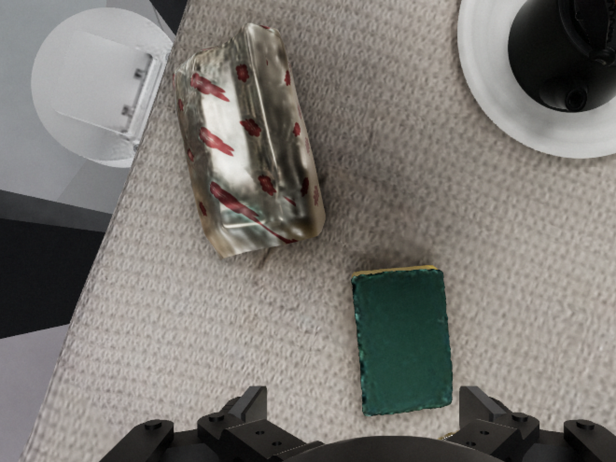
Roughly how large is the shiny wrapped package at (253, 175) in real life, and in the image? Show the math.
Actual span ≈ 13.5 cm
Edges: (222, 44), (270, 247)
Span in pixels = √((270 - 222)² + (247 - 44)²) = 209 px
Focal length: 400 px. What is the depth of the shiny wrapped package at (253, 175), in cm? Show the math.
Distance from the camera = focal length · actual span / span in pixels = 400 · 13.5 / 209 = 25.8 cm
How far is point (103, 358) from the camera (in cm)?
29.3
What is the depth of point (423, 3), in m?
0.298
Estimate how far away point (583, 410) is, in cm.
30.2
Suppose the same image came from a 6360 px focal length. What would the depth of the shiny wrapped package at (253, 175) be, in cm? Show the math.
Distance from the camera = focal length · actual span / span in pixels = 6360 · 13.5 / 209 = 410.8 cm
